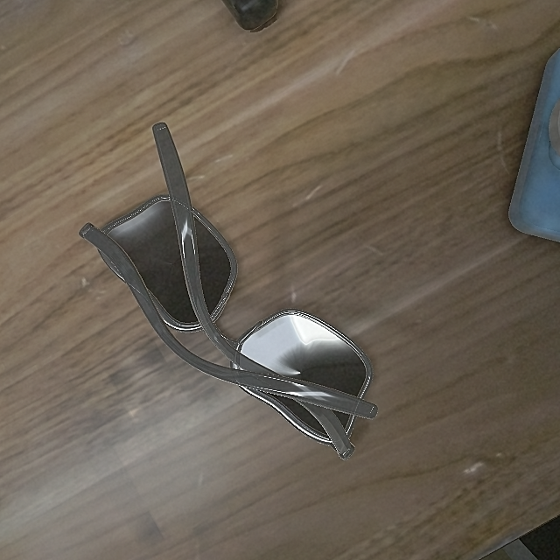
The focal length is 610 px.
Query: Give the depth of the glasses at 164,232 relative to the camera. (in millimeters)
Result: Roughly 266mm.
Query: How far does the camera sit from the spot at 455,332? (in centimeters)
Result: Roughly 26cm.
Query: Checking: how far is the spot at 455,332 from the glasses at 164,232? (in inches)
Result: Roughly 5in.
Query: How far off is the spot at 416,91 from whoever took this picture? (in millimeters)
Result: Roughly 269mm.
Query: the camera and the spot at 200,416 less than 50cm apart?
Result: Yes.
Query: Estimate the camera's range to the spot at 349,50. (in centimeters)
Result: Roughly 27cm.
